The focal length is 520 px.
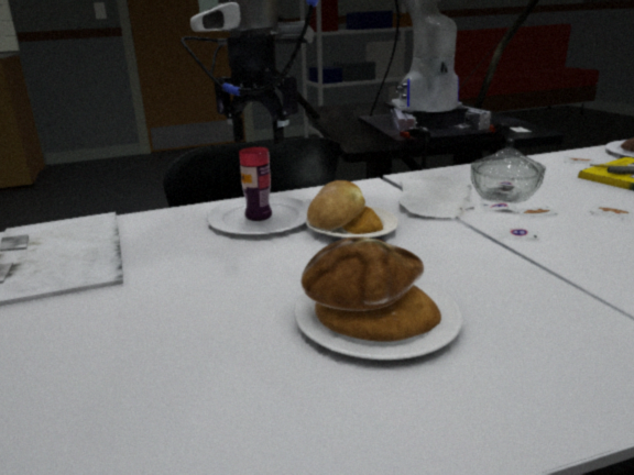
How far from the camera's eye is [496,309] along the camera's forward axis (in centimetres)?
61.8

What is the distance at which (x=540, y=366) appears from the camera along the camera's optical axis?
20.44 inches

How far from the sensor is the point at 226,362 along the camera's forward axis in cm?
53.1

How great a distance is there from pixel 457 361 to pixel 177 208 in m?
0.633

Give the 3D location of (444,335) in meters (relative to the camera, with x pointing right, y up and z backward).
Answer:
(0.132, -0.103, -0.549)

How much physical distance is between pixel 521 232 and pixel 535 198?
19.0cm

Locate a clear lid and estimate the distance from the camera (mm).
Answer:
(525, 166), 919 mm

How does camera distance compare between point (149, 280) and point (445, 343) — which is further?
point (149, 280)

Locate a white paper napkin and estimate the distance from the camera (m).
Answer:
(436,190), 1.013 m

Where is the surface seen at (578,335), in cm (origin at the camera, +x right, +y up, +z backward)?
(27.7, -10.5, -56.7)

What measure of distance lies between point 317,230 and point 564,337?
14.88 inches

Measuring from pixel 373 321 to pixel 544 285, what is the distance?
26.0cm

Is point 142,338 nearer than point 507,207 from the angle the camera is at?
Yes

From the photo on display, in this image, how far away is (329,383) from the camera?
1.638 feet

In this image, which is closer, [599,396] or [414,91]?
[599,396]

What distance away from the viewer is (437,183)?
1062 mm

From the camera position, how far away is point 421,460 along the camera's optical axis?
413mm

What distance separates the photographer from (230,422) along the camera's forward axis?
45.1 cm

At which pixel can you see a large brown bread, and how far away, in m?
(385, 269), 0.529 m

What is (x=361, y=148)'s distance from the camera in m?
1.332
